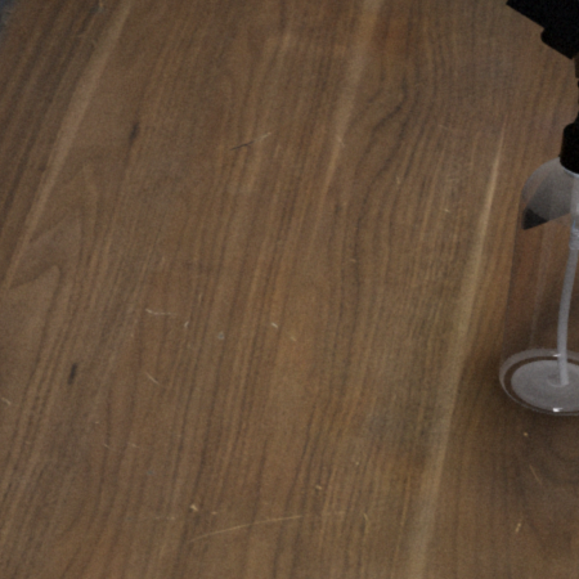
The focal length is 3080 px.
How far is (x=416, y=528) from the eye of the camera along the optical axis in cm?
170.3

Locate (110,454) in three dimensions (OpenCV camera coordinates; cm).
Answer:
(-10.1, 9.3, 174.2)

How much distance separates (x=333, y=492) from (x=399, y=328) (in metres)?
0.179

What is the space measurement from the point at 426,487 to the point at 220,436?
0.403 ft

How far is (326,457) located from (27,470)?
17.0 centimetres

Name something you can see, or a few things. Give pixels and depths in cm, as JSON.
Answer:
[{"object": "clear dispenser bottle", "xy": [541, 326], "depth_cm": 177.6}]

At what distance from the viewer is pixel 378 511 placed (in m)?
1.713

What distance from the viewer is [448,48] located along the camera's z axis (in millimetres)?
2195

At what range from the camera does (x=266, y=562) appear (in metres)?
1.667

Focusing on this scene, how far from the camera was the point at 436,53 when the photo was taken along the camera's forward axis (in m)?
2.187

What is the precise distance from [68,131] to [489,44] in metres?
0.335

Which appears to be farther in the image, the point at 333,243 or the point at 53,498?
the point at 333,243

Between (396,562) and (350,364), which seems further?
(350,364)

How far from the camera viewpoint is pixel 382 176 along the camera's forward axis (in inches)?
79.98

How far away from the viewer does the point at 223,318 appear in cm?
187.1

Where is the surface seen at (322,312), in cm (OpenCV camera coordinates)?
(2.0, 1.4, 188.5)

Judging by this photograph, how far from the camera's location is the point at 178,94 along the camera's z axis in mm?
2109

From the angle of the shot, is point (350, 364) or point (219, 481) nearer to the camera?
point (219, 481)
